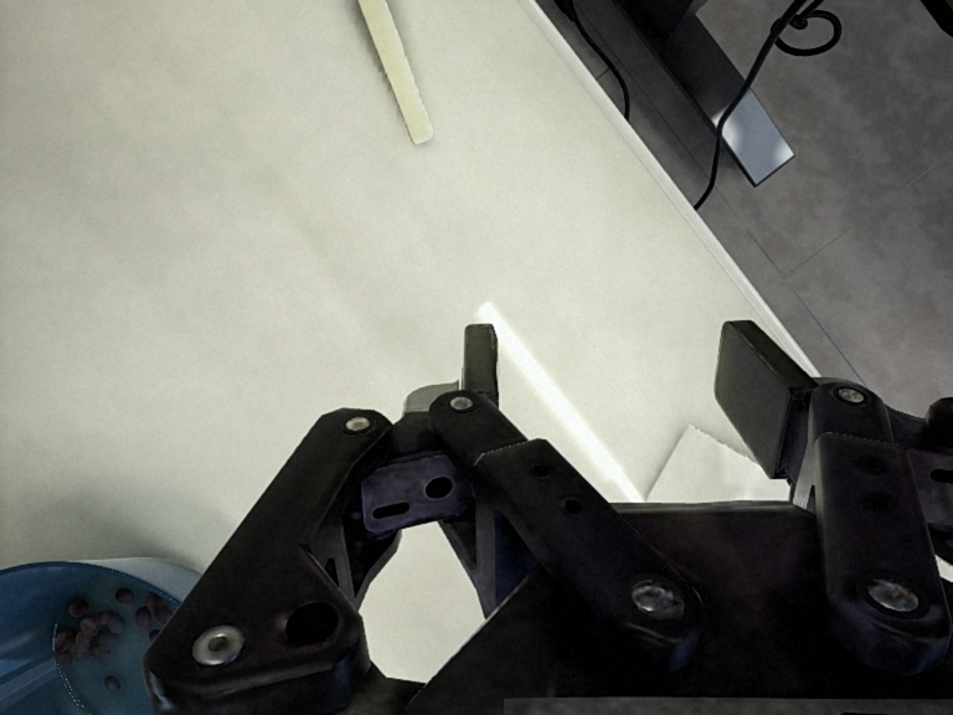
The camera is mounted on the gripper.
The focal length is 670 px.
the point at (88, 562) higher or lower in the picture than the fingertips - Lower
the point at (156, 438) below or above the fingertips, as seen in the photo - Below
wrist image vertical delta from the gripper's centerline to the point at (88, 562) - Down 14.1 centimeters
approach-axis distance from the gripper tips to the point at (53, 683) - 10.1 centimeters
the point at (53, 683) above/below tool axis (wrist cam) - Down 25.5 centimeters
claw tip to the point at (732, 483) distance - 19.2 centimeters
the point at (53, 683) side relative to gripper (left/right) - Left
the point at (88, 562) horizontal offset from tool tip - Left 20.5 centimeters
